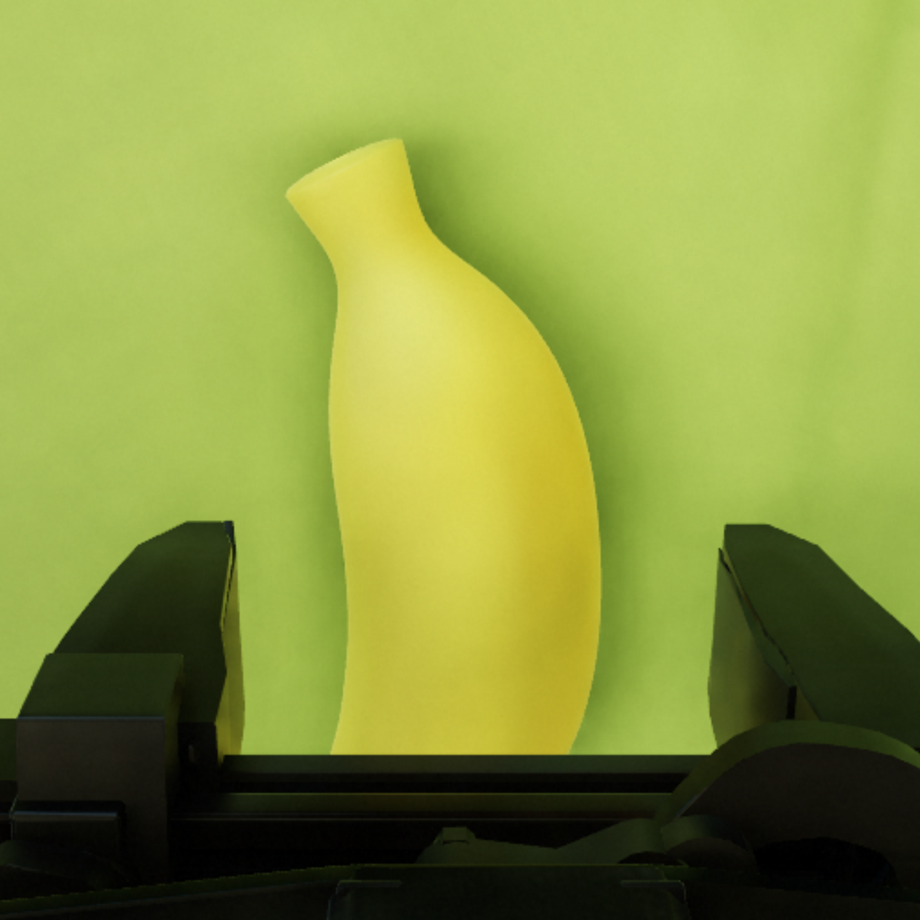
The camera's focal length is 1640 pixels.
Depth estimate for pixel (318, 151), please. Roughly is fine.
20 cm
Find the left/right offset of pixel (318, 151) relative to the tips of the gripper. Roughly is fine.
left 2 cm
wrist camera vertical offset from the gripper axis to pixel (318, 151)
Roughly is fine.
up 5 cm
